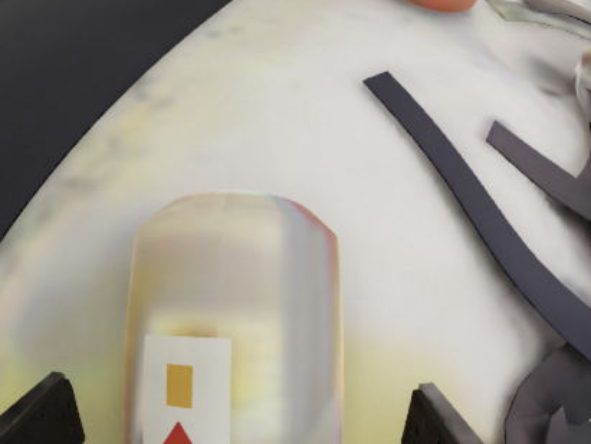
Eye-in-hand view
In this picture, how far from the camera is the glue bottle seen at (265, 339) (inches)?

2.8 in

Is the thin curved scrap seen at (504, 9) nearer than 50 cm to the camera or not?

Yes

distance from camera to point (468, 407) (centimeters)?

12.2 cm

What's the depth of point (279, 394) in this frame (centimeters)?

6.9 cm

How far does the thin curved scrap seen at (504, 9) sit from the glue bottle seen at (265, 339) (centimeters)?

29.6 cm

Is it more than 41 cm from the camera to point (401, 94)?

No

